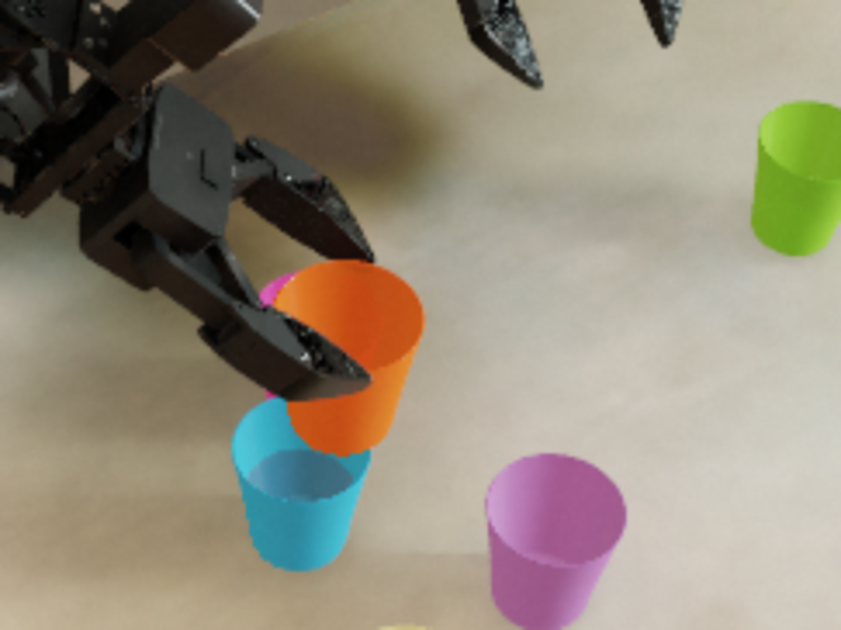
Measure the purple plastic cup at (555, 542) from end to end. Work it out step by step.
Actual span ~ 10.0 cm
Endpoints: (555, 454), (555, 629)
Span in the image = 629 - 454 = 175 px
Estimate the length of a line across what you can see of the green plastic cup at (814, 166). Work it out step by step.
Actual span ~ 10.2 cm
Endpoints: (807, 255), (820, 104)
Span in the image = sqrt((820 - 807)**2 + (255 - 104)**2) = 152 px
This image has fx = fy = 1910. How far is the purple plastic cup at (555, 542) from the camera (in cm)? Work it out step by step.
Depth = focal length * actual span / span in the image = 1910 * 10.0 / 175 = 109.1 cm
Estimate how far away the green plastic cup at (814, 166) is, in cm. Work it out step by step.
Depth = focal length * actual span / span in the image = 1910 * 10.2 / 152 = 128.2 cm
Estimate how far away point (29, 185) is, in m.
0.88
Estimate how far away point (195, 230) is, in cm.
87.8
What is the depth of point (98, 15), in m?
0.84
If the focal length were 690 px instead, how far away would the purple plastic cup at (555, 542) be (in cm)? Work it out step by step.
Depth = focal length * actual span / span in the image = 690 * 10.0 / 175 = 39.4 cm
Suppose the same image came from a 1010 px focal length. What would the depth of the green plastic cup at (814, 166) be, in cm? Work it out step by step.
Depth = focal length * actual span / span in the image = 1010 * 10.2 / 152 = 67.8 cm
